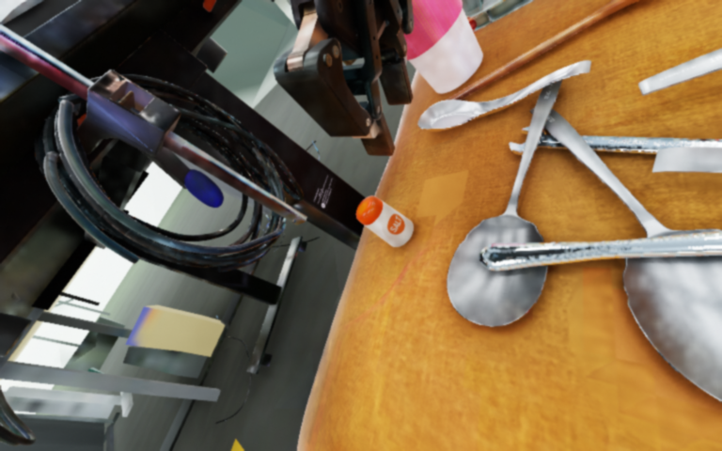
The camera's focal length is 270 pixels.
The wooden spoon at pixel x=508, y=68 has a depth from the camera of 28.6cm.
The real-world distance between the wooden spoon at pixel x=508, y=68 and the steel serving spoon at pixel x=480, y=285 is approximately 23.8cm.
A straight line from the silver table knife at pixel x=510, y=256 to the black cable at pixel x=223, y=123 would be 26.7cm long.
